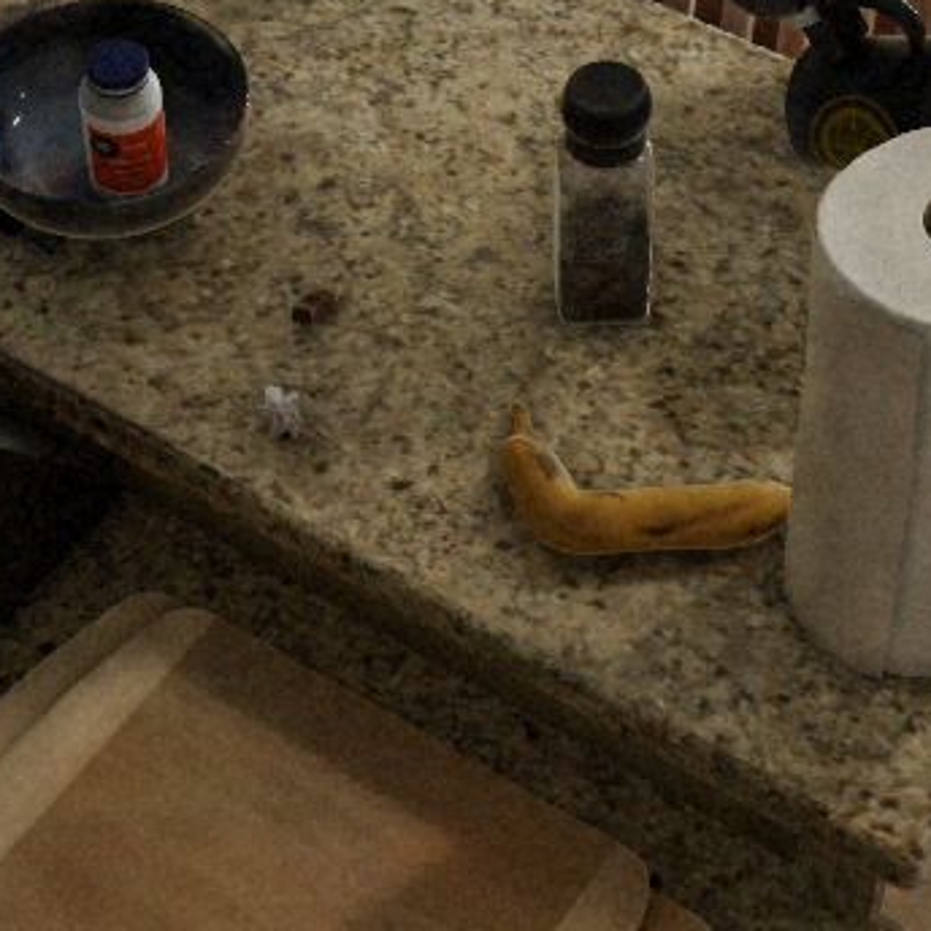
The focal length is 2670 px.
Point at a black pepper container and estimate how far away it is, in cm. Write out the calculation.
Location: (618, 244)
Opposite edges: (554, 225), (654, 228)
Apparent size = sqrt((654 - 554)^2 + (228 - 225)^2) = 100 px
True size: about 5.8 cm
Distance = focal length * true size / apparent size = 2670 * 5.8 / 100 = 154.9 cm
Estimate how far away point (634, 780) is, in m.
1.55
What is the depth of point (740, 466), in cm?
155.4
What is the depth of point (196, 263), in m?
1.69
